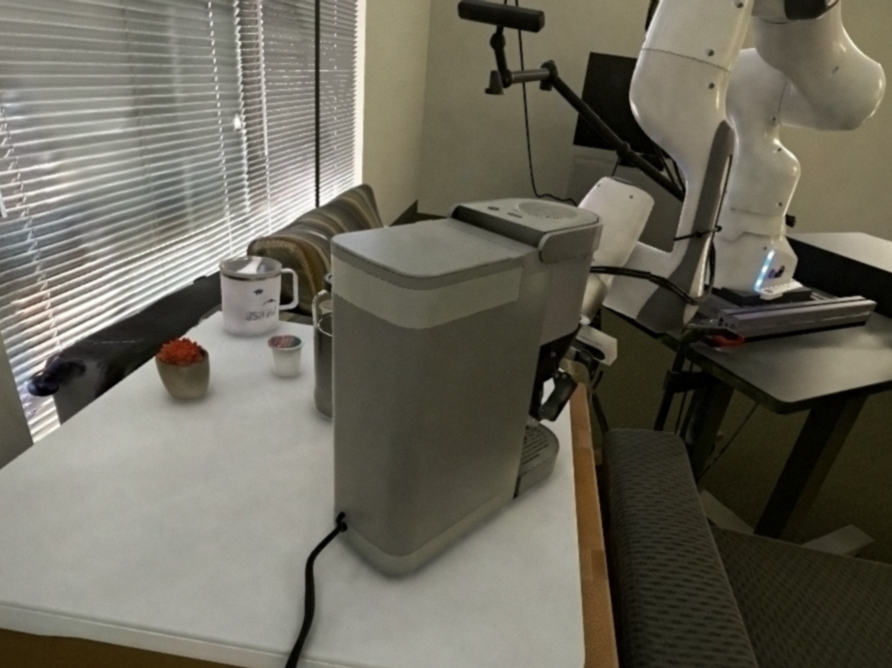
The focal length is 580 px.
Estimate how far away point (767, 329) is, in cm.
103.1
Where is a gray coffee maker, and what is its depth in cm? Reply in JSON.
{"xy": [433, 286], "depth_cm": 40.6}
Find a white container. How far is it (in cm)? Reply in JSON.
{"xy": [250, 313], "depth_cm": 90.4}
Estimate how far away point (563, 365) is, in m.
1.094
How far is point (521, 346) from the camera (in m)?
0.528
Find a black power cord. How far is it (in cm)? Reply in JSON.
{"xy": [301, 640], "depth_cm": 46.3}
